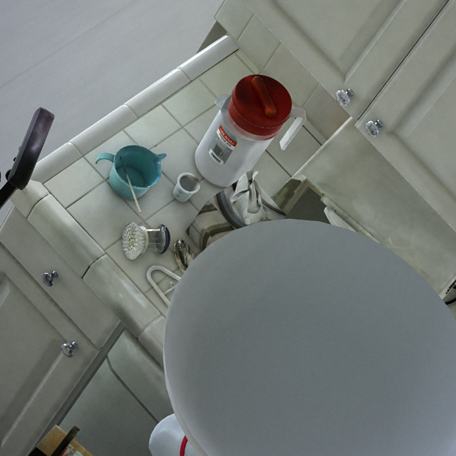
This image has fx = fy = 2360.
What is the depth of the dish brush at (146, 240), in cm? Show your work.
Actual size ≈ 9.1 cm
Edges: (123, 240), (170, 240)
Size in the image = 170 - 123 = 47 px
Distance from the camera = focal length × actual size / size in the image = 2360 × 9.1 / 47 = 456.9 cm
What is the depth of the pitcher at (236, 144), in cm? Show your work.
Actual size ≈ 11.3 cm
Edges: (210, 126), (258, 159)
Size in the image = √((258 - 210)² + (159 - 126)²) = 58 px
Distance from the camera = focal length × actual size / size in the image = 2360 × 11.3 / 58 = 459.8 cm
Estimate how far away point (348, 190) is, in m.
4.48
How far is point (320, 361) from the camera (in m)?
2.53
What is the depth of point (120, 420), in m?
4.63
